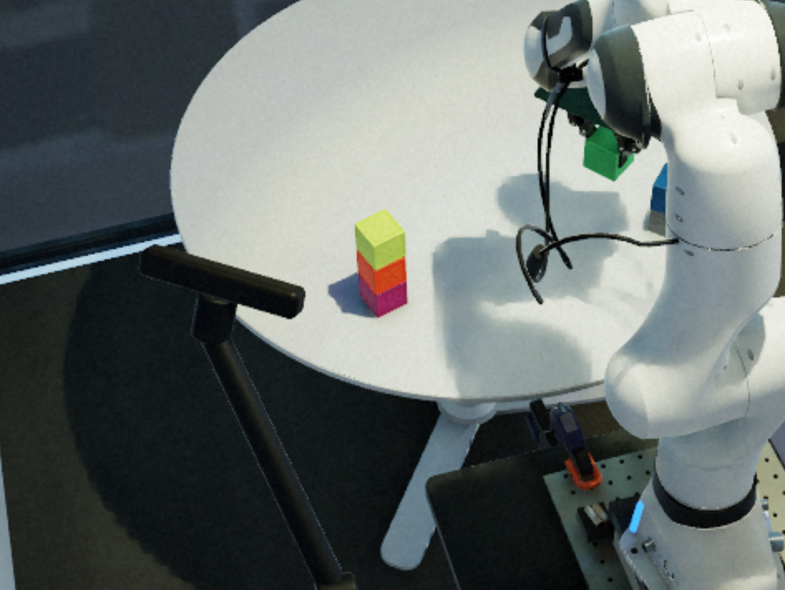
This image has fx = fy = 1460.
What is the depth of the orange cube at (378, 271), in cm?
216.0
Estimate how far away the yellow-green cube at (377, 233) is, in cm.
211.8
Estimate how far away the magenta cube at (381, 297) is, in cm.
216.0
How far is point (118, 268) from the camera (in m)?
3.216
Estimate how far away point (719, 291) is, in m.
1.414
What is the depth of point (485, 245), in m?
2.254
